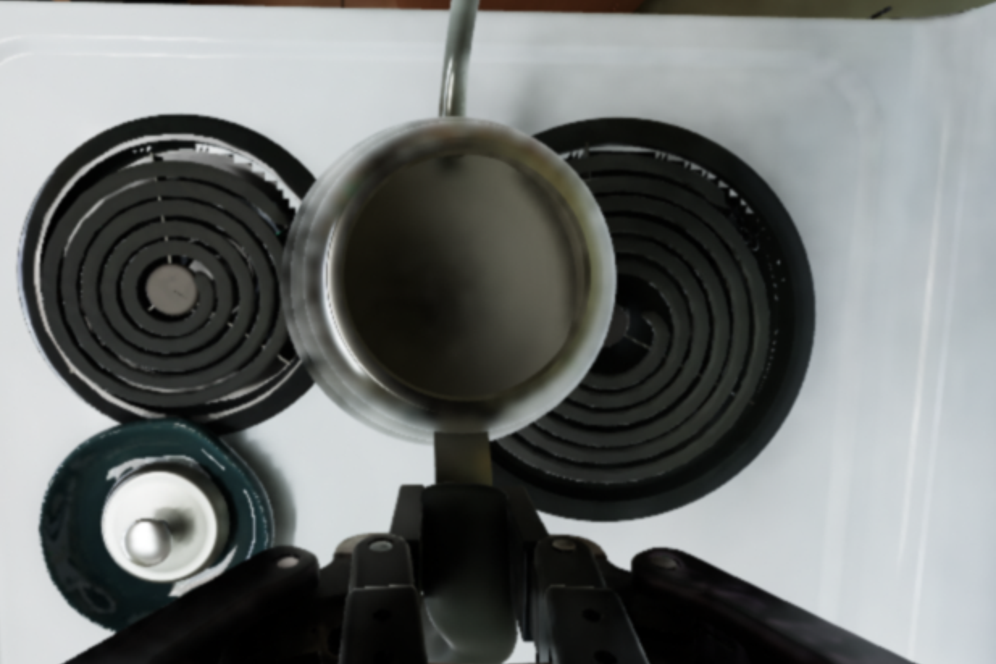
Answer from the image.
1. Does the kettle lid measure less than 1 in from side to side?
No
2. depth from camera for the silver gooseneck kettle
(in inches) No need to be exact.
9 in
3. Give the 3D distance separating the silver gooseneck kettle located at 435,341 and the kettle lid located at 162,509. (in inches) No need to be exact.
8 in
